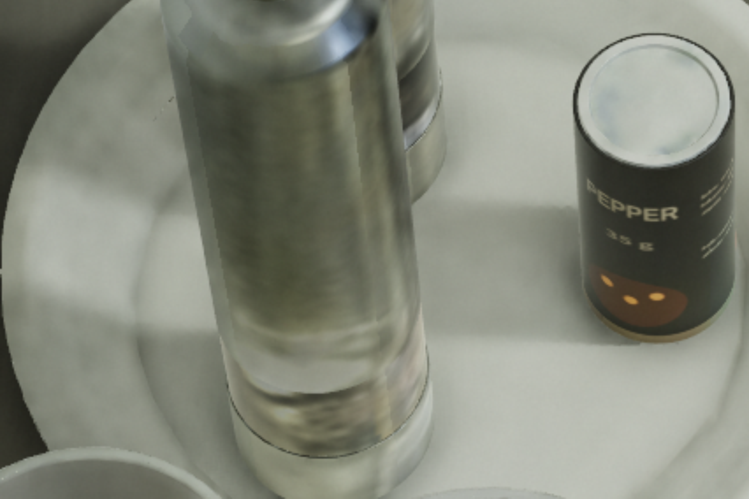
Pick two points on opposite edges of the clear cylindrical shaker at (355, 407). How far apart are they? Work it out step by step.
True span ~ 5.1 cm
Opposite edges: (234, 428), (432, 395)
Apparent span = sqrt((432 - 234)**2 + (428 - 395)**2) = 201 px
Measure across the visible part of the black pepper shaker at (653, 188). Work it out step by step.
True span ~ 4.0 cm
Opposite edges: (576, 188), (734, 188)
Apparent span = 734 - 576 = 158 px
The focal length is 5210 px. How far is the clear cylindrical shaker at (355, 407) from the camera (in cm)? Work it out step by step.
Distance from the camera = focal length * true span / apparent span = 5210 * 5.1 / 201 = 132.2 cm
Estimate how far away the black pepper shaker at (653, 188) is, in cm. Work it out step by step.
Distance from the camera = focal length * true span / apparent span = 5210 * 4.0 / 158 = 131.9 cm
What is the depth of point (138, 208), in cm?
136.9
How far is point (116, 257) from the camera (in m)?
1.360
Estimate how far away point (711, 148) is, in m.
1.279
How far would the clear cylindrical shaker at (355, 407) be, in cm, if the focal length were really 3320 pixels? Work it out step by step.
Distance from the camera = focal length * true span / apparent span = 3320 * 5.1 / 201 = 84.2 cm
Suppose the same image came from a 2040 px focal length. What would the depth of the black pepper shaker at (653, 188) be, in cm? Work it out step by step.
Distance from the camera = focal length * true span / apparent span = 2040 * 4.0 / 158 = 51.6 cm
